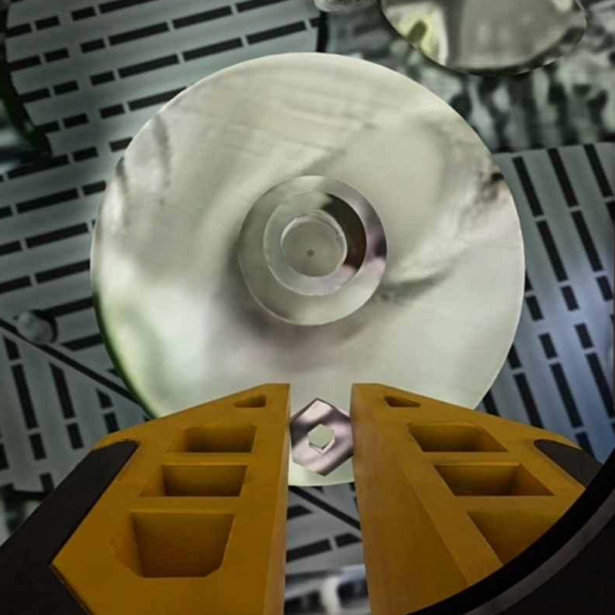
check: width of the small nut at (307, 420) < 2.2 cm?
Answer: Yes
